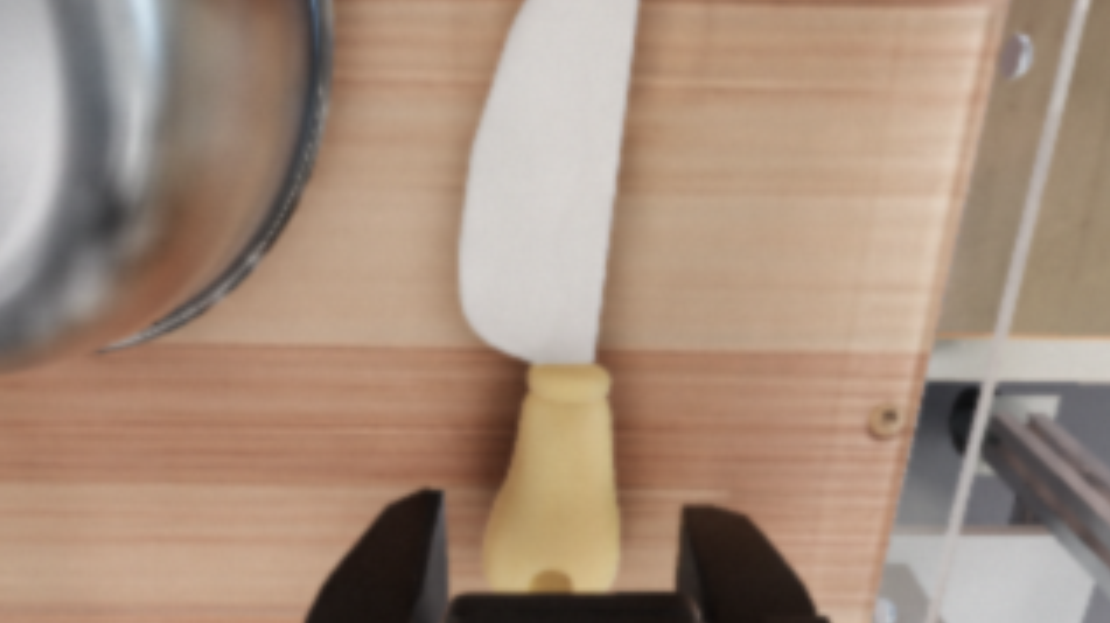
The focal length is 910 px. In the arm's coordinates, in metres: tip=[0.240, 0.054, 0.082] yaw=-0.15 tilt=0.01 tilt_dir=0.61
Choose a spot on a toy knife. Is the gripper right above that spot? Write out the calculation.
Toy knife: pixel (558, 99)
Spot straight below the gripper: (564, 535)
Offset right in the image ≈ -0.001 m
Offset up in the image ≈ 0.077 m
Image right, in the arm's axes = (cos(yaw), sin(yaw)) = (cos(-0.15), sin(-0.15)) = (0.989, -0.149)
Image up, in the arm's axes = (-sin(yaw), cos(yaw)) = (0.149, 0.989)
Move = offset right * image right + offset up * image up = -0.001 * (0.989, -0.149) + 0.077 * (0.149, 0.989) = (0.010, 0.076) m
New position = tip + move = (0.240, 0.054) + (0.010, 0.076) = (0.250, 0.130) m
Distance to move = sqrt(0.010^2 + 0.076^2) = 0.077 m
Lined up (within 0.02 m)? 0.077 >= 0.02, so no
